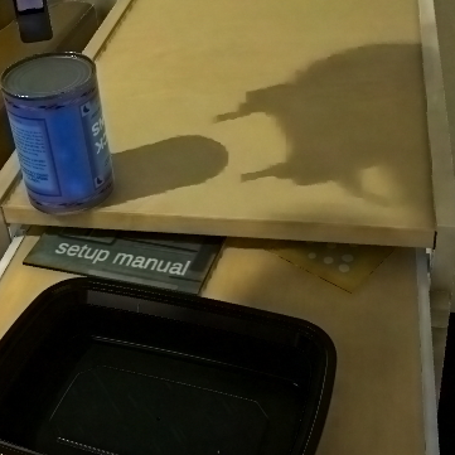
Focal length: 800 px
Judging by the image, how wide do you think the blue canister located at (x=71, y=165) is?
2.8 inches.
Measure longest side of the blue canister located at (x=71, y=165).
5.3 inches.
How far away does the blue canister located at (x=71, y=165) sit from the point where this was shot?
24.9 inches.
